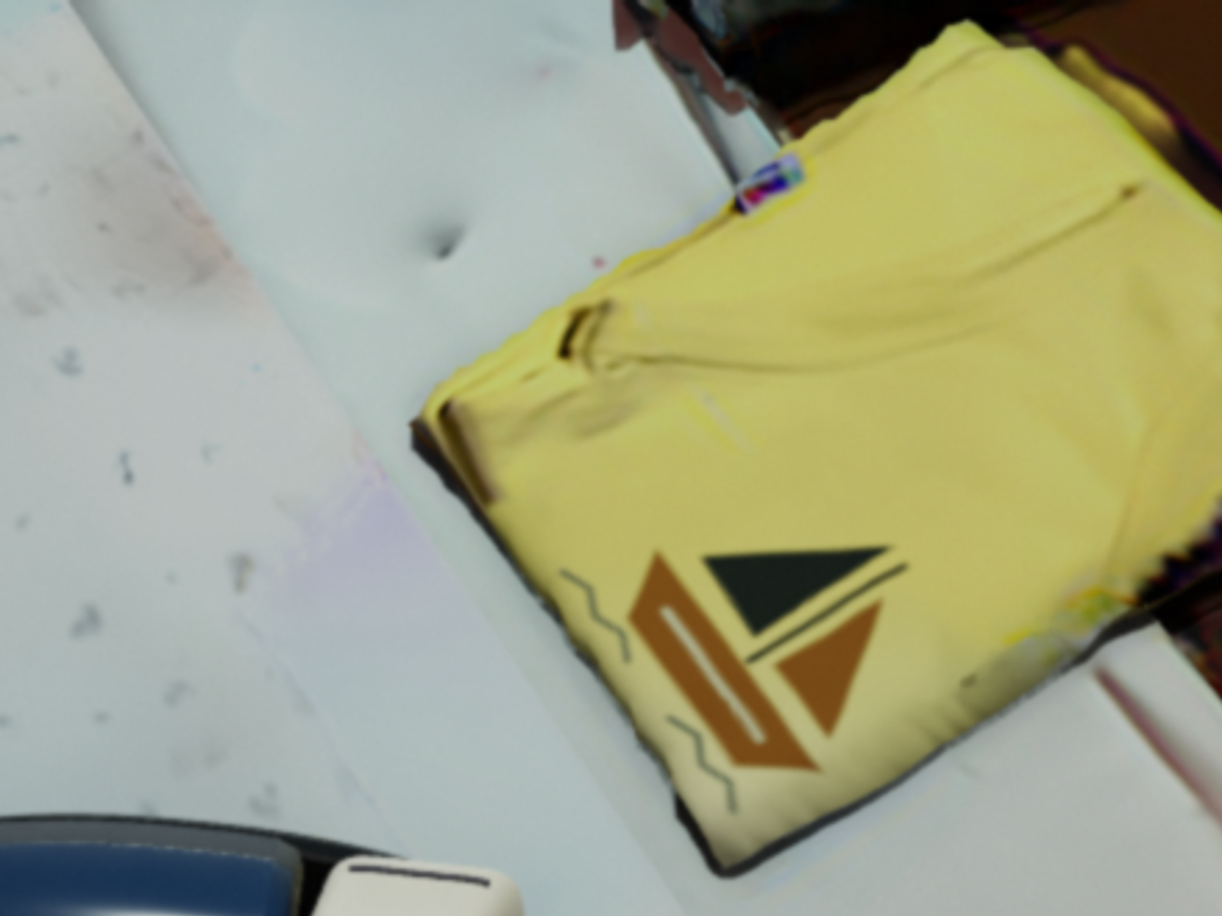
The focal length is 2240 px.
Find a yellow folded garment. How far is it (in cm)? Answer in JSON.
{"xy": [794, 496], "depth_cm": 56.3}
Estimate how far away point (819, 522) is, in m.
0.56
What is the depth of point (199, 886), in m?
0.43
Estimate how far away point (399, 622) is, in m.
0.56
